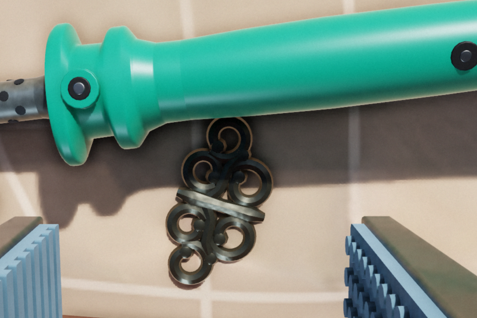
(1) Which is closest to the camera between the green soldering iron and the dark metal ornament at (x=242, y=215)?
Solution: green soldering iron
(2) Actual length of the dark metal ornament at (x=242, y=215), please. (in m) A rough figure will do.
Solution: 0.04
(3) The dark metal ornament at (x=242, y=215) — how wide is it in reality? (in m) A rough figure will do.
Solution: 0.02
